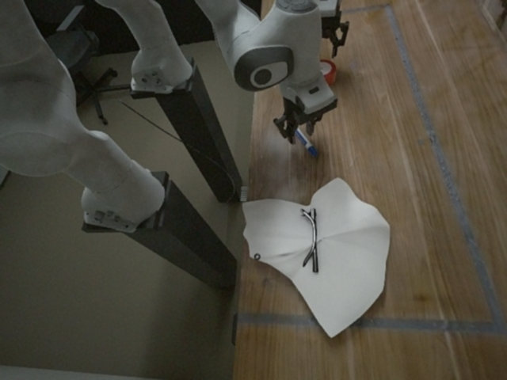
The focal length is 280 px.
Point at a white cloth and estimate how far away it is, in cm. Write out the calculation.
Pixel: (358, 244)
Edge pixels: (280, 199), (377, 297)
Size in pixels = sqrt((377 - 280)^2 + (297 - 199)^2) = 138 px
True size: about 29.4 cm
Distance = focal length * true size / size in pixels = 280 * 29.4 / 138 = 59.7 cm
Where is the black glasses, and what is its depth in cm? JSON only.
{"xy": [311, 213], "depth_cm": 62.6}
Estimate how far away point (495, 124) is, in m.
0.70
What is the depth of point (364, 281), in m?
0.54
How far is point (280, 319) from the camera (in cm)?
57.1
